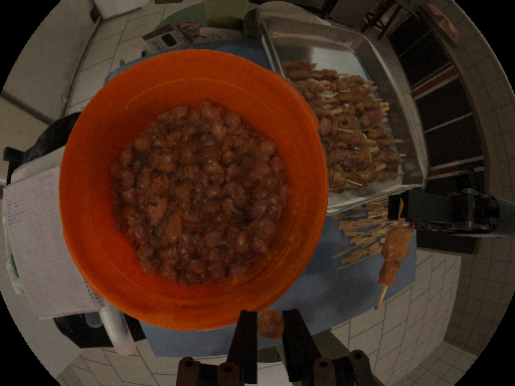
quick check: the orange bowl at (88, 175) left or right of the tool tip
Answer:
Left.
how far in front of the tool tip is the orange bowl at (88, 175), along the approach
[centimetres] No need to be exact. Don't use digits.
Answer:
Six centimetres.
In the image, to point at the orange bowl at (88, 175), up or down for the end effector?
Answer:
Up.
